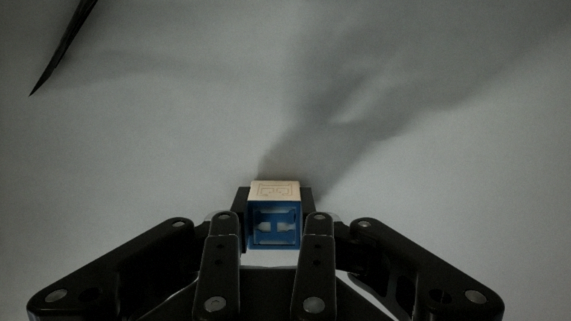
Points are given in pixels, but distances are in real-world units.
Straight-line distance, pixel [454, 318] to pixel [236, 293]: 2.3in.
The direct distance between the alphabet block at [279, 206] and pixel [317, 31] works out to 3.8in.
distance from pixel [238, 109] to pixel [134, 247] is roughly 3.6in
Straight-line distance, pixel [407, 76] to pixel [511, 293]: 6.7in.
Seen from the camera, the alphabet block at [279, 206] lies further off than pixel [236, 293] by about 3.0in.
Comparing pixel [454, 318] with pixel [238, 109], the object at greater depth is pixel [238, 109].
